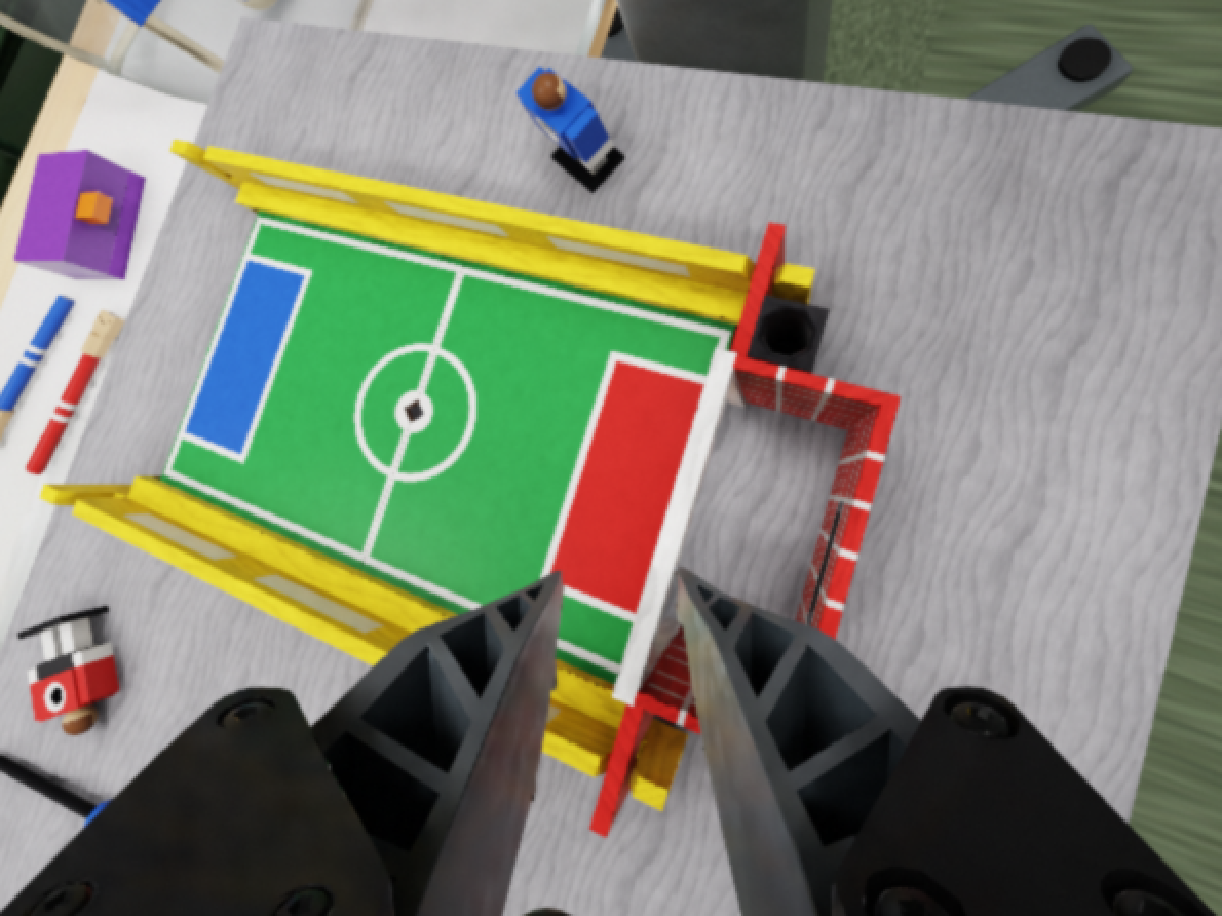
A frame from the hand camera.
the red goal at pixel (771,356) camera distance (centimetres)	17.8
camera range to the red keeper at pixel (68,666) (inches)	10.2
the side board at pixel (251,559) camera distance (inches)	9.3
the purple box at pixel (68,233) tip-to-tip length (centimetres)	10.8
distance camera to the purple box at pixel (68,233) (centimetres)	48.2
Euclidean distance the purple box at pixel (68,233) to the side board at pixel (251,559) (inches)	17.1
